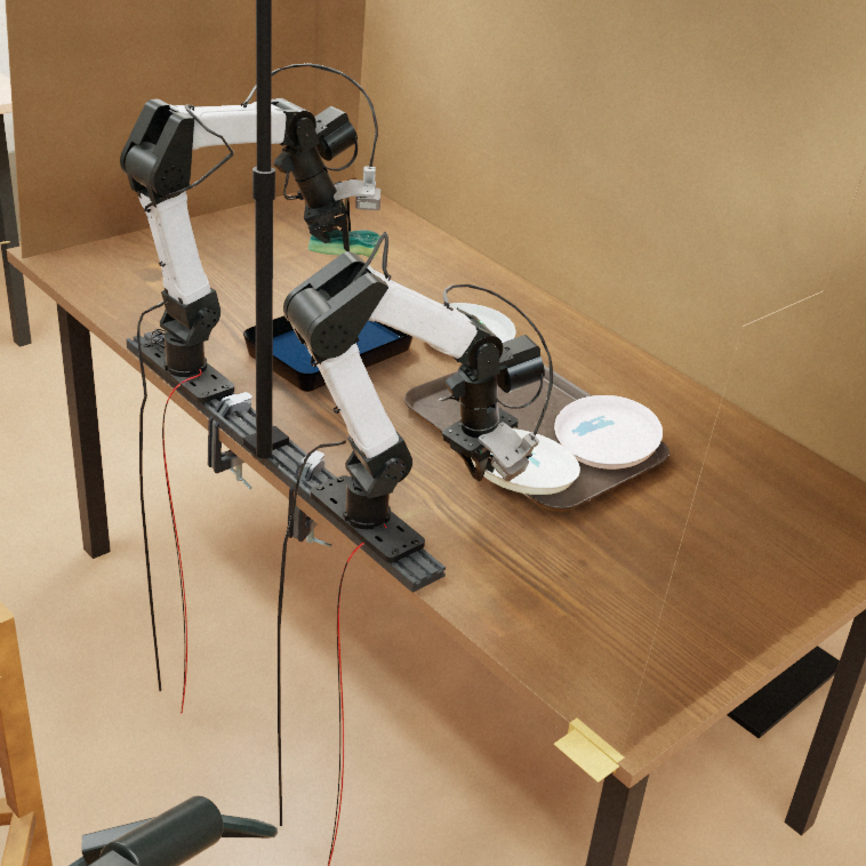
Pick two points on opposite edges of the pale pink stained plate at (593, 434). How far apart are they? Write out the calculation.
Physical size ≈ 18.4 cm
Edges: (555, 432), (662, 432)
Apparent size = 662 - 555 = 107 px
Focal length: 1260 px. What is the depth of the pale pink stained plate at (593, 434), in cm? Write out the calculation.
Distance = focal length · physical size / apparent size = 1260 · 18.4 / 107 = 216.7 cm
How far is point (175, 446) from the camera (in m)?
3.253
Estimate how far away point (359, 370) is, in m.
1.688
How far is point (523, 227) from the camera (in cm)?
258.4
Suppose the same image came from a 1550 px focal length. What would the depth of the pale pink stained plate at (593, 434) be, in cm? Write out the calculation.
Distance = focal length · physical size / apparent size = 1550 · 18.4 / 107 = 266.5 cm
